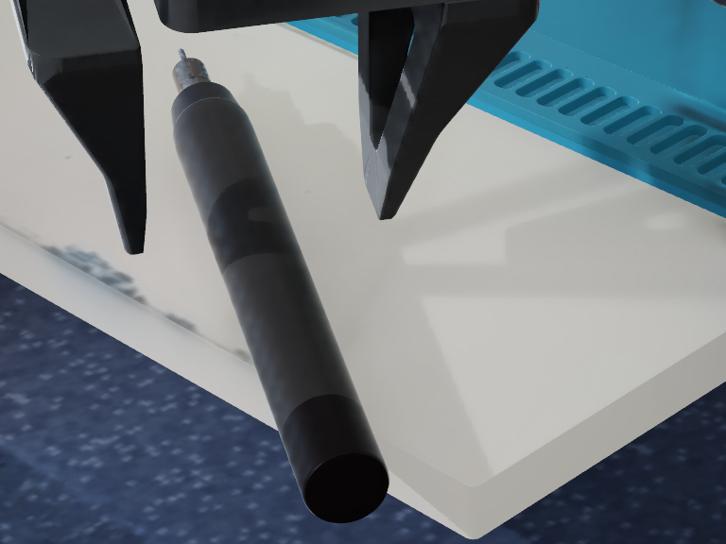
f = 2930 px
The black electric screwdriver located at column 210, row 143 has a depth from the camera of 632 mm.
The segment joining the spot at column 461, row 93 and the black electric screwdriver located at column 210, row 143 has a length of 85 mm.
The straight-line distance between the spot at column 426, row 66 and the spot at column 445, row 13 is 17 mm.
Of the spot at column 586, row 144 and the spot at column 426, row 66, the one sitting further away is the spot at column 586, row 144.
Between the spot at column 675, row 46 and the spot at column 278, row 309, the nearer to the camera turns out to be the spot at column 278, row 309.
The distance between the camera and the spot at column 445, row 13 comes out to 540 mm.
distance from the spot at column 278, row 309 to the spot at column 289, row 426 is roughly 34 mm
